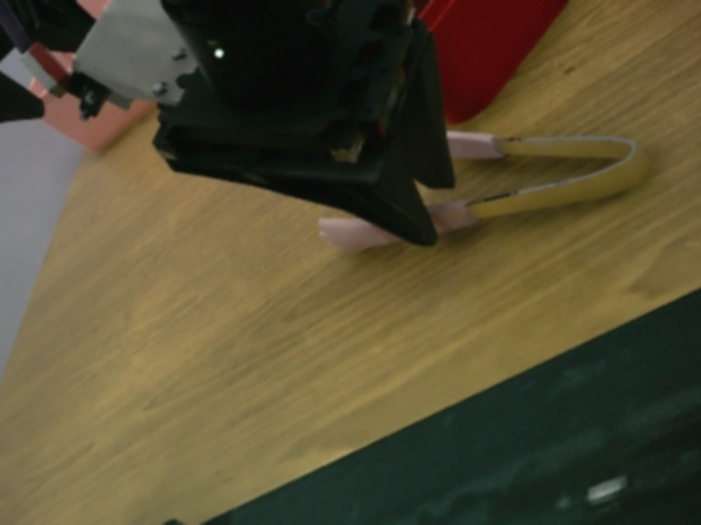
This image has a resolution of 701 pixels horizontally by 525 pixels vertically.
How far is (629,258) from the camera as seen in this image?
368mm

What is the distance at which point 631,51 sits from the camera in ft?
1.433

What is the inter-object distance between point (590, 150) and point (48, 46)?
0.330 m

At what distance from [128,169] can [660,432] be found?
2.104 feet

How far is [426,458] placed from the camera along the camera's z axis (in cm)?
38.2

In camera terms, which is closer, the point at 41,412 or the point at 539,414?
the point at 539,414

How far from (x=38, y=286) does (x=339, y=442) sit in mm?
518

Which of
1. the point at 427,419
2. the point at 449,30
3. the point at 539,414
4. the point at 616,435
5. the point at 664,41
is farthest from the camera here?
the point at 449,30

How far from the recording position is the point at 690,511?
0.290 m

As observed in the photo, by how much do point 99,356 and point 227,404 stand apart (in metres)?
0.195

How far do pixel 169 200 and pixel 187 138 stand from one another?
0.367m

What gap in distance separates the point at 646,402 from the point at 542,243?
0.103m

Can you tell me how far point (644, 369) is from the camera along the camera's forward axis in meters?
0.331

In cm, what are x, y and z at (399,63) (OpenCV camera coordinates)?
(1.9, -7.8, 37.2)

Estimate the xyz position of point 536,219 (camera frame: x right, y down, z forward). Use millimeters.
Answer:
(81, -19, 420)

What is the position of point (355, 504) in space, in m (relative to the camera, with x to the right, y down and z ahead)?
(0.002, 0.101, 0.397)

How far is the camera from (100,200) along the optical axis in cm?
87.0

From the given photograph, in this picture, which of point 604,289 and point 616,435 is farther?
point 604,289

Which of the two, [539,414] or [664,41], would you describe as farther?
[664,41]

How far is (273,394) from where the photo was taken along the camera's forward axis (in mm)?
492

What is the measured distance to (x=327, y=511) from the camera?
407 mm

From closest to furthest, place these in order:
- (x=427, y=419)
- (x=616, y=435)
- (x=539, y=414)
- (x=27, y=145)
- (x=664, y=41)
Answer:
(x=616, y=435) → (x=539, y=414) → (x=427, y=419) → (x=664, y=41) → (x=27, y=145)

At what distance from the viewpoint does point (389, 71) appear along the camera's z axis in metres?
0.369
